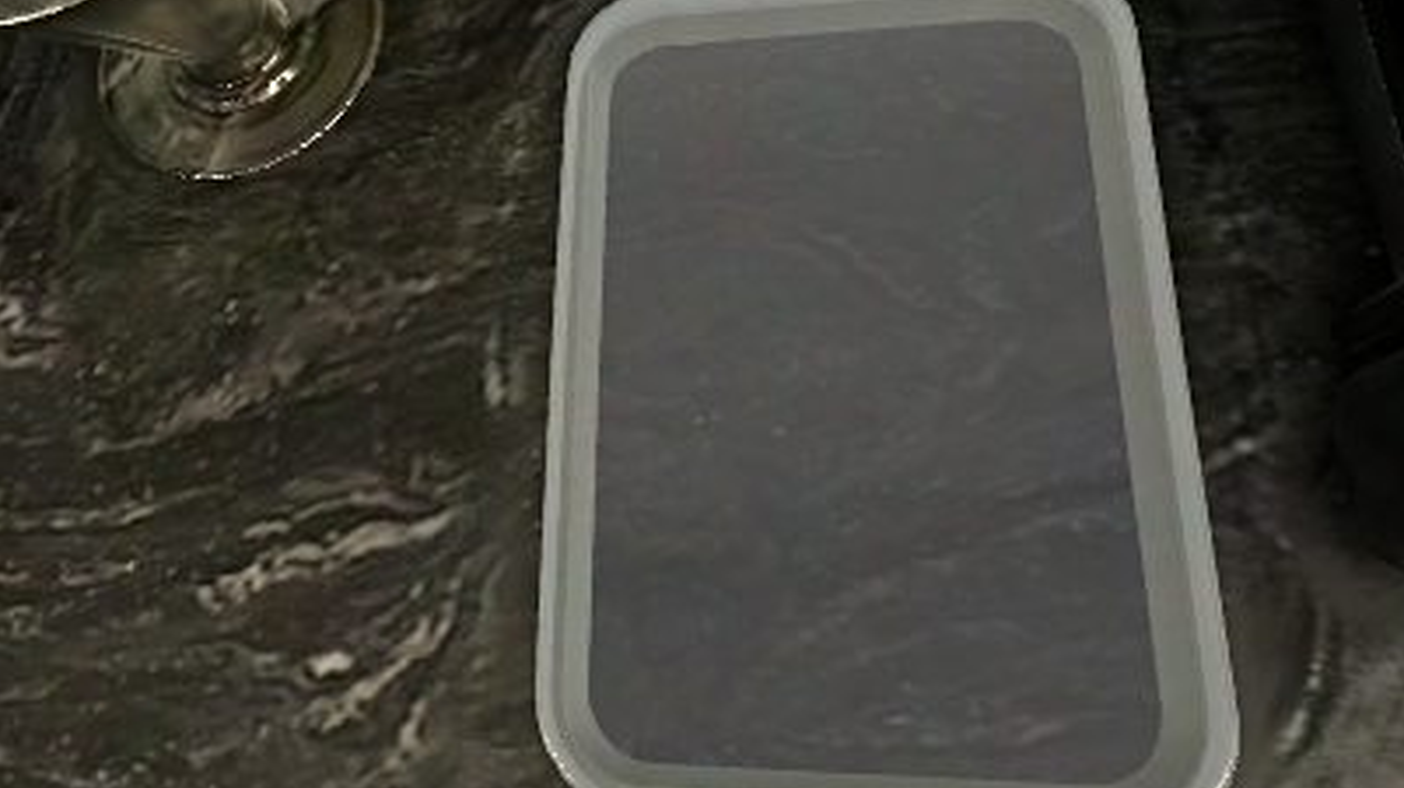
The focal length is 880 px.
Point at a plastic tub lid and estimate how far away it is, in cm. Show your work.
Location: (905, 467)
Opposite edges: (550, 402), (1189, 402)
Size in the image = 1189 - 550 = 639 px
Physical size ≈ 14.8 cm
Depth = focal length × physical size / size in the image = 880 × 14.8 / 639 = 20.4 cm
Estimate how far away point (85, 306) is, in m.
0.27
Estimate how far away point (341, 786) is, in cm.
21.7
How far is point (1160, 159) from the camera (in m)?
0.23
